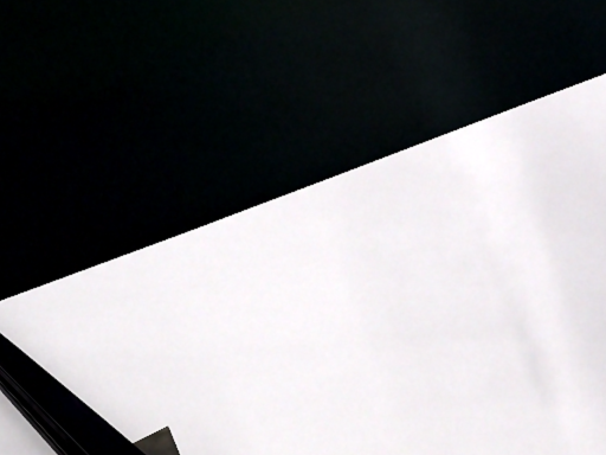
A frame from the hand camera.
- distant one of the black tweezers seen at x=85, y=446, point x=552, y=247: Point x=552, y=247
- depth to point x=577, y=147: 18.1 centimeters
- point x=71, y=141 distance from viewpoint: 12.8 centimeters
- depth to point x=309, y=341: 13.9 centimeters
- lens-to-point x=373, y=410 distance: 14.3 centimeters
